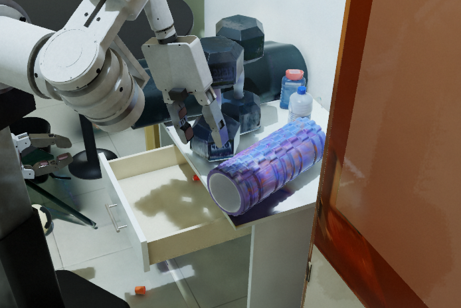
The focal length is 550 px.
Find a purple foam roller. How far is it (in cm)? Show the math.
Position in the image: (280, 159)
Edges: (213, 200), (322, 128)
Size in the image = sqrt((322 - 213)^2 + (200 - 128)^2) = 131 px
Physical size ≈ 35.7 cm
Distance = focal length * physical size / size in the image = 550 * 35.7 / 131 = 149.9 cm
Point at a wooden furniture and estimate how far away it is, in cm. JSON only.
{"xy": [347, 9], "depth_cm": 87.5}
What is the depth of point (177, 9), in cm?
238.9
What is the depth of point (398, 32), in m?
0.78
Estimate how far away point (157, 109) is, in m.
1.65
